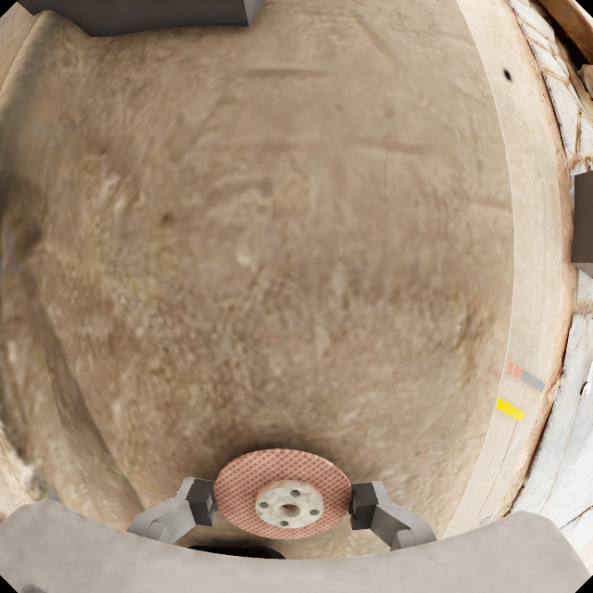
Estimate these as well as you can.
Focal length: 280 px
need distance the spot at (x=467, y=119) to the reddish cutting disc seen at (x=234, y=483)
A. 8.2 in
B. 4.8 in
A. 8.2 in
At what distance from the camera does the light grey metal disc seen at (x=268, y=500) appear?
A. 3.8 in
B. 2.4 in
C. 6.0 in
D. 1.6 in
A. 3.8 in
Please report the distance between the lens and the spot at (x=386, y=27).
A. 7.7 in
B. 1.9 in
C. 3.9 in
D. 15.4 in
C. 3.9 in
